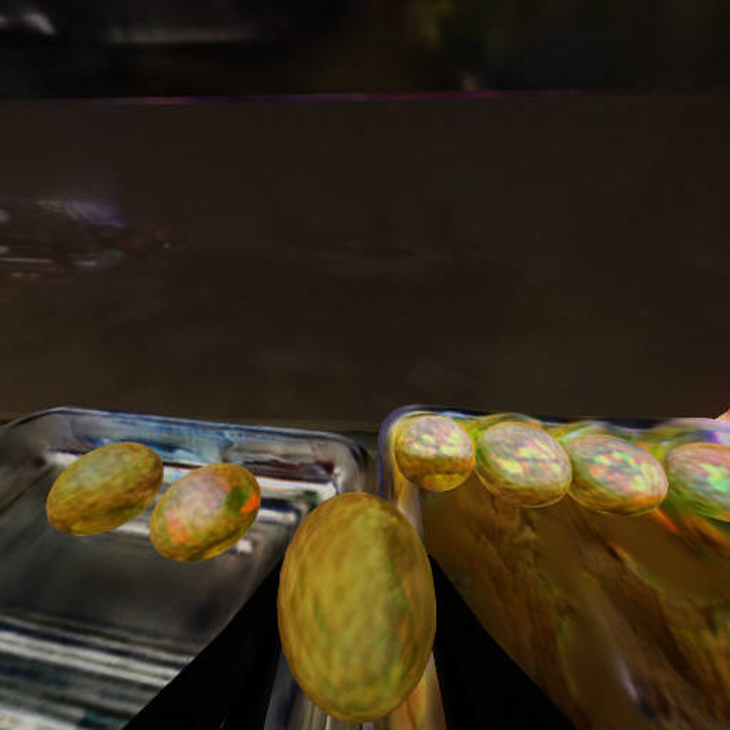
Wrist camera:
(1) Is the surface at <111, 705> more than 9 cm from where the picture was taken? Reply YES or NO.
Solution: YES
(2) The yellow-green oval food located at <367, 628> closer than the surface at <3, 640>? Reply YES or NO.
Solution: YES
